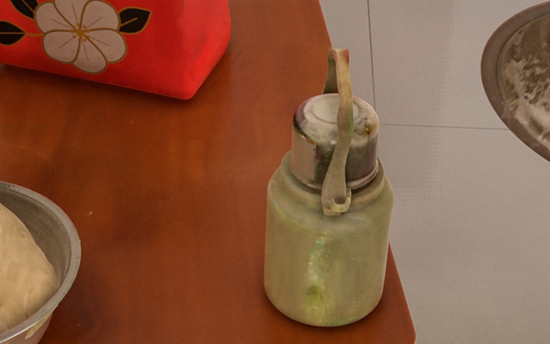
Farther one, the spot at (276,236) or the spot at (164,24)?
the spot at (164,24)

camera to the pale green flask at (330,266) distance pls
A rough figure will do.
94 cm

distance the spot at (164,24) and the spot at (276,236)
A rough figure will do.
33 cm

